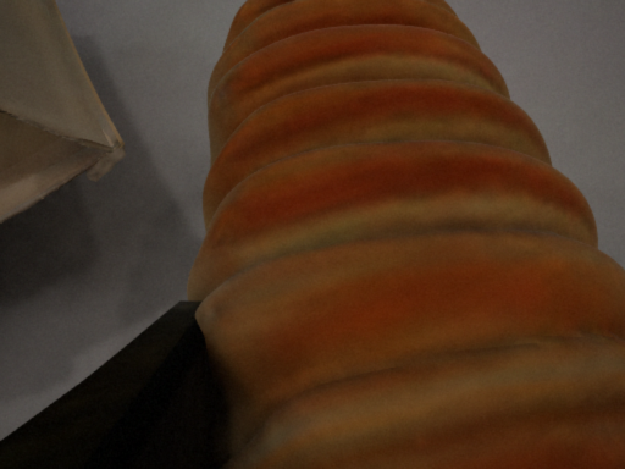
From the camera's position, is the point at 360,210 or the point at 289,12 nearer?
the point at 360,210

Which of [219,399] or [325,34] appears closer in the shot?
[219,399]

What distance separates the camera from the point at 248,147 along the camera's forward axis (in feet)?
0.264

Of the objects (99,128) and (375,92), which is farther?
(99,128)

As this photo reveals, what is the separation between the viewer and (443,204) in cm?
6.4

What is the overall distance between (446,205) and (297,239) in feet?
0.062

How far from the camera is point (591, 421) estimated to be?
0.165 feet

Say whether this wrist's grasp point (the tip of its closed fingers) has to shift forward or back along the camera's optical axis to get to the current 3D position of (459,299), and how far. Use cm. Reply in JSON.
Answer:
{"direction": "back", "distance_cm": 2.1}

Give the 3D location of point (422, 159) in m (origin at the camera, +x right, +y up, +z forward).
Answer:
(0.014, 0.010, 0.066)

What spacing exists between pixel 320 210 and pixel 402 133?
21mm

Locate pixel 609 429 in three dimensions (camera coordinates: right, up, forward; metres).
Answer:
(0.029, -0.019, 0.051)

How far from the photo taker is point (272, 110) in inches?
3.13

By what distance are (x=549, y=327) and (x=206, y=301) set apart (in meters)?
0.039

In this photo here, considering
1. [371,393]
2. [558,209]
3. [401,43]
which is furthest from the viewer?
[401,43]

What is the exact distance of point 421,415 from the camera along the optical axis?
0.154 feet

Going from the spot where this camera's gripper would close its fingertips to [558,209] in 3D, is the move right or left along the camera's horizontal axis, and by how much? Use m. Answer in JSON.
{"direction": "right", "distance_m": 0.018}

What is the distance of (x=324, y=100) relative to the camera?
3.04 inches

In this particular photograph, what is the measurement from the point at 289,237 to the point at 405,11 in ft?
0.217

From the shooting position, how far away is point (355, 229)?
0.206 feet

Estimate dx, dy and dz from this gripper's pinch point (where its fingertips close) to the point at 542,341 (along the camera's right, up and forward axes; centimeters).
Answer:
(1.0, 0.6, -2.0)

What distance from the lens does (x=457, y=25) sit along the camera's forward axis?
0.363 ft

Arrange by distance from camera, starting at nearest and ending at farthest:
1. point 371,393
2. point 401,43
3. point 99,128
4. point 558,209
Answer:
point 371,393, point 558,209, point 401,43, point 99,128

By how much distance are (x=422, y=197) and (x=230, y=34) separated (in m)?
0.083

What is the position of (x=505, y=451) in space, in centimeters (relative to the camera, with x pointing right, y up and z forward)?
(1.8, -2.0, 4.8)

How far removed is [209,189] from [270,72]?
0.076 feet

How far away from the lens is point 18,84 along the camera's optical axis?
0.157 m

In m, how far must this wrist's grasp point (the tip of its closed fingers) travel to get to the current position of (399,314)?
0.025
